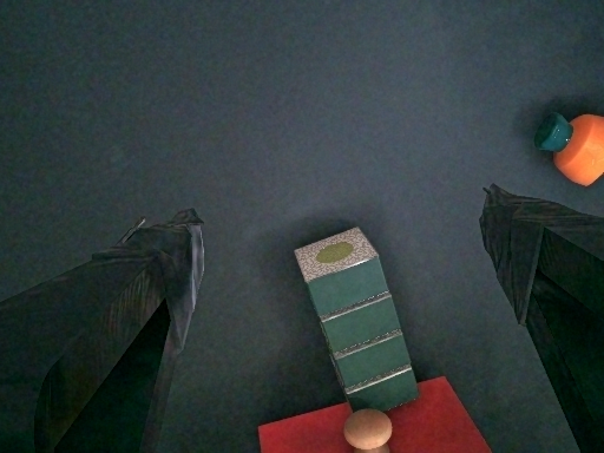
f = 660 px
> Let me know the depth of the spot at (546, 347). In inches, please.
About 4.9 in.
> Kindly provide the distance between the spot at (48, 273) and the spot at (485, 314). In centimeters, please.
About 24.4 cm.
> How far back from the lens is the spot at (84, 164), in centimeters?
About 31.3 cm.
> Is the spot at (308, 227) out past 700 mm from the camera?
No.
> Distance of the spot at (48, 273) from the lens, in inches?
About 13.0 in.
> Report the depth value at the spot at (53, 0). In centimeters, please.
About 28.3 cm.
